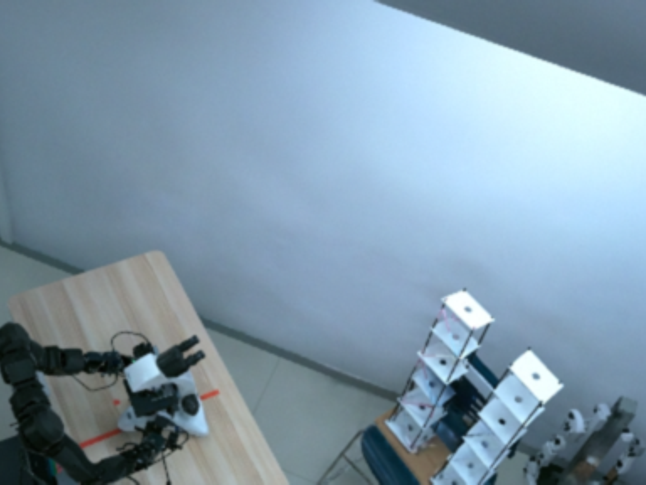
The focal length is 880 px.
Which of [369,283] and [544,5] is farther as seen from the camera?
[369,283]

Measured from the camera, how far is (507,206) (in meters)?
2.934

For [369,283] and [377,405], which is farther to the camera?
[377,405]

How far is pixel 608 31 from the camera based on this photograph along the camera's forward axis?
1691 millimetres

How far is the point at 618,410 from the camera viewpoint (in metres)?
3.265

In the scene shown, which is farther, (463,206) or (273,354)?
(273,354)

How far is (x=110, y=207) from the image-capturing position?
146.39 inches

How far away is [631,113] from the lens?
2.519 meters

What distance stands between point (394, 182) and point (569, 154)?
2.030 ft

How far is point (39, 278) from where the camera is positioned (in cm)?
413.0

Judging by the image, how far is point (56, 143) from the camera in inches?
139.46

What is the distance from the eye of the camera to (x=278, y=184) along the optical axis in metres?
3.252

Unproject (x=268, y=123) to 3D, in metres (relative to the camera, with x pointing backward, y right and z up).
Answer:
(-3.053, -0.189, 0.410)

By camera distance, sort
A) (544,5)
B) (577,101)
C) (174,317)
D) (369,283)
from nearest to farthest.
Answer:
(544,5) < (577,101) < (174,317) < (369,283)

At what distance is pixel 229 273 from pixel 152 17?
122.6 centimetres

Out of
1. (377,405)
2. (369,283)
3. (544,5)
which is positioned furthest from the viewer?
(377,405)

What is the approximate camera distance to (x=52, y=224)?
3957 millimetres

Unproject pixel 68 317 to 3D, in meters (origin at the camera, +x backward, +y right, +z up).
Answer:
(-3.179, -0.914, -0.268)

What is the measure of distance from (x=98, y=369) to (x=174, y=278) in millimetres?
580

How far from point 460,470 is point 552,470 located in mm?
908

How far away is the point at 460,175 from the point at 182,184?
3.717ft

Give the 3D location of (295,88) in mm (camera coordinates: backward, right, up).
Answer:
(-2898, -91, 505)

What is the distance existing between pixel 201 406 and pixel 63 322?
611 millimetres
